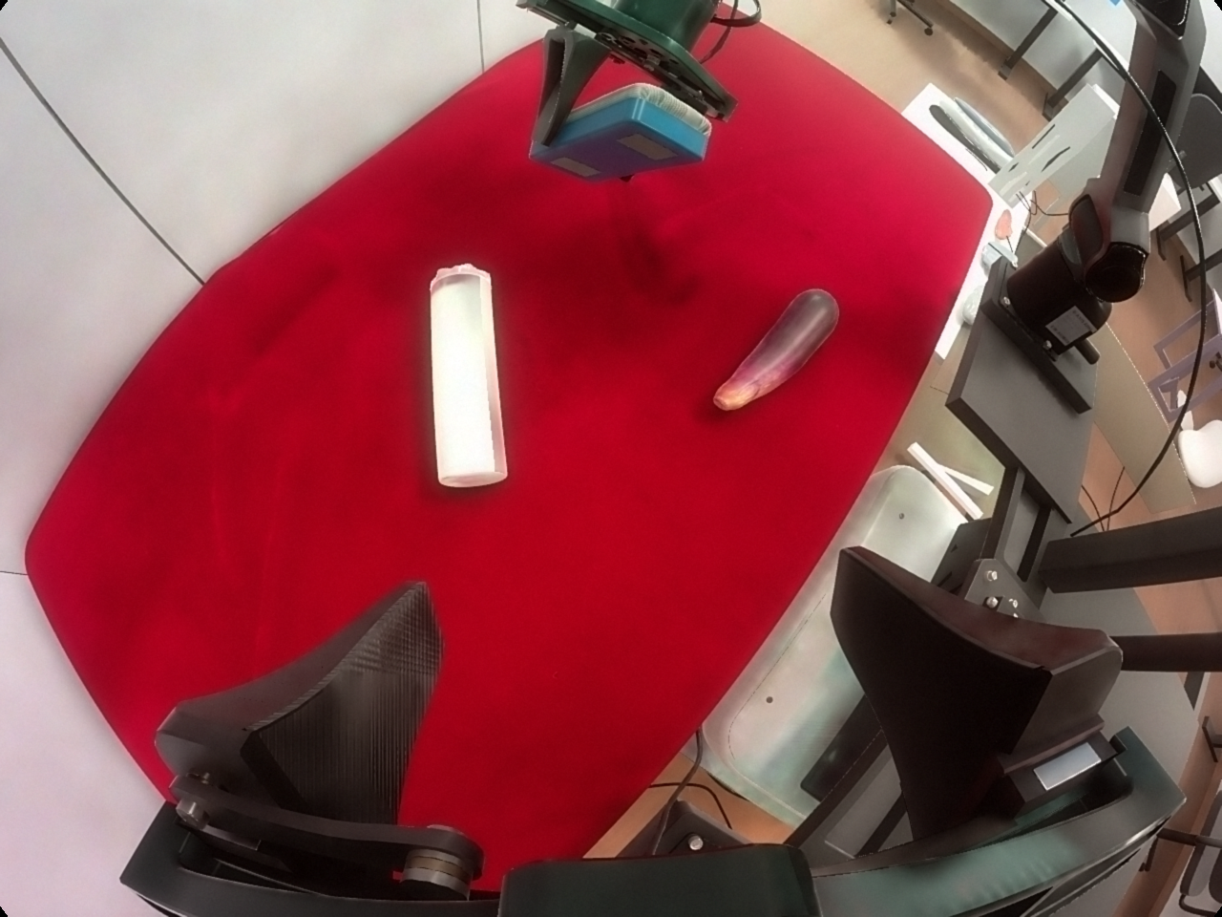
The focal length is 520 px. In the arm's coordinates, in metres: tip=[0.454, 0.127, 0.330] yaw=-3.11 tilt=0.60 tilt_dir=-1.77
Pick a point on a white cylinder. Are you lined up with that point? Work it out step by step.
White cylinder: at (457, 425)
Going straight down, the gripper lands at: (576, 588)
Gap right in the picture ≈ -0.077 m
Gap up in the picture ≈ 0.111 m
Picture right, in the arm's axes = (cos(yaw), sin(yaw)) = (cos(-3.11), sin(-3.11)) = (-1.000, -0.032)
Picture up, in the arm's axes = (-sin(yaw), cos(yaw)) = (0.032, -1.000)
Move = gap right × picture right + gap up × picture up = -0.077 × (-1.000, -0.032) + 0.111 × (0.032, -1.000) = (0.081, -0.109) m
Target = tip + move = (0.454, 0.127) + (0.081, -0.109) = (0.535, 0.018) m
Distance to move = √(0.081² + (-0.109)²) = 0.136 m
Lined up (within 0.02 m)? 0.136 ≥ 0.02, so no
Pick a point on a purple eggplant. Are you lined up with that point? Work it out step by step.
Purple eggplant: at (760, 367)
Going straight down, the gripper lands at: (576, 588)
Gap right in the picture ≈ 0.149 m
Gap up in the picture ≈ 0.155 m
Picture right, in the arm's axes = (cos(yaw), sin(yaw)) = (cos(-3.11), sin(-3.11)) = (-1.000, -0.032)
Picture up, in the arm's axes = (-sin(yaw), cos(yaw)) = (0.032, -1.000)
Move = gap right × picture right + gap up × picture up = 0.149 × (-1.000, -0.032) + 0.155 × (0.032, -1.000) = (-0.144, -0.160) m
Target = tip + move = (0.454, 0.127) + (-0.144, -0.160) = (0.310, -0.033) m
Distance to move = √((-0.144)² + (-0.160)²) = 0.215 m
Lined up (within 0.02 m)? 0.215 ≥ 0.02, so no
